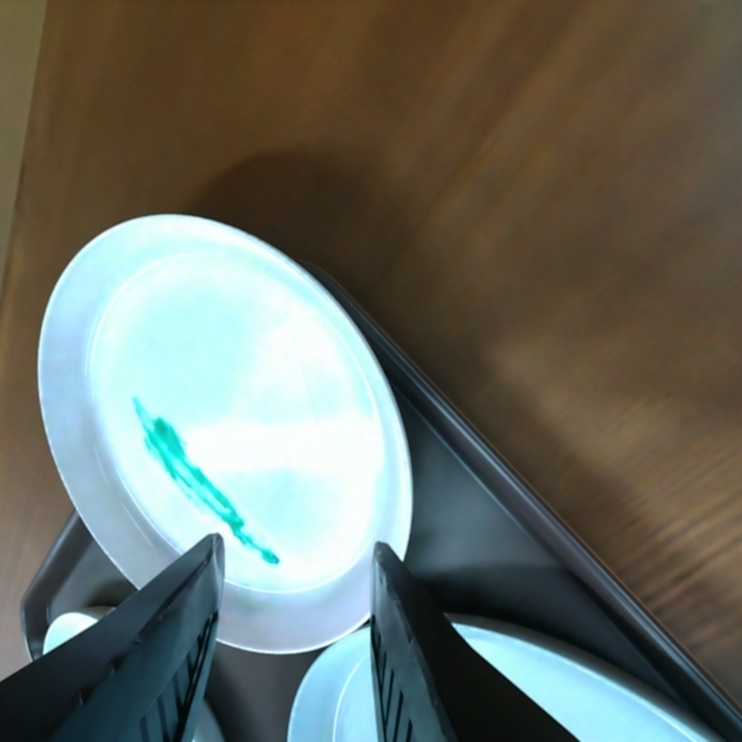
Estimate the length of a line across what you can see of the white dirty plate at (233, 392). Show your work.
Actual size ~ 18.3 cm
Edge pixels: (95, 237), (356, 628)
Size in the image = sqrt((356 - 95)**2 + (628 - 237)**2) = 470 px
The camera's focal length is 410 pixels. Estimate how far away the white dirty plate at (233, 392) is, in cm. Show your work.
Distance from the camera = focal length * actual size / size in the image = 410 * 18.3 / 470 = 16.0 cm
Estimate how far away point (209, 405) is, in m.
0.179
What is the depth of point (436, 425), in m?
0.141
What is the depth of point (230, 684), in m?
0.224
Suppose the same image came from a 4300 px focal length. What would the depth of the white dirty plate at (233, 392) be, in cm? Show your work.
Distance from the camera = focal length * actual size / size in the image = 4300 * 18.3 / 470 = 167.4 cm
